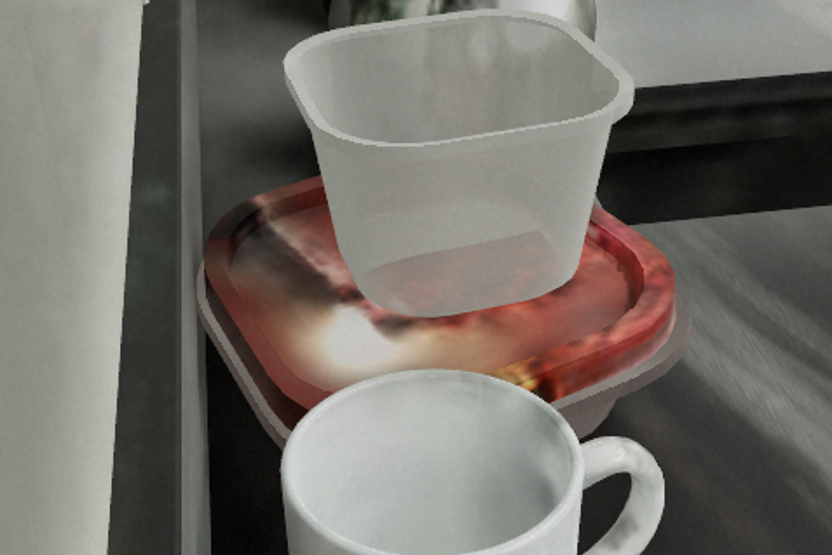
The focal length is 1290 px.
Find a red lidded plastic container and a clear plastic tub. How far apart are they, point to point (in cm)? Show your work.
Red lidded plastic container: pixel (592, 400), depth: about 43.3 cm
Clear plastic tub: pixel (489, 196), depth: about 42.8 cm
Offset in the image plane: about 7.6 cm
Depth offset = 43.3 - 42.8 = 0.5 cm
Straight-line distance = sqrt(offset in the image plane^2 + depth offset^2) = sqrt(7.6^2 + 0.5^2) = 7.6 cm
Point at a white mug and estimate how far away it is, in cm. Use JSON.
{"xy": [374, 461], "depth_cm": 38.2}
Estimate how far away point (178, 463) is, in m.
0.32
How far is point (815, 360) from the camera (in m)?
0.52
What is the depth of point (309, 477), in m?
0.36
